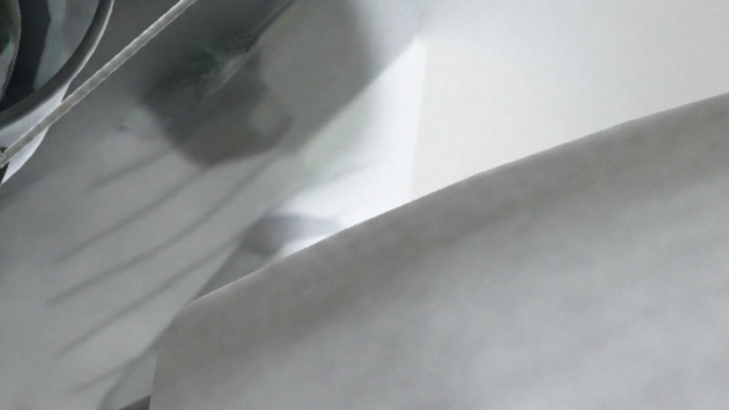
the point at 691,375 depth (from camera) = 0.265 meters
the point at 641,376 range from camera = 0.266 meters
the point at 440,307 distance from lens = 0.281 meters
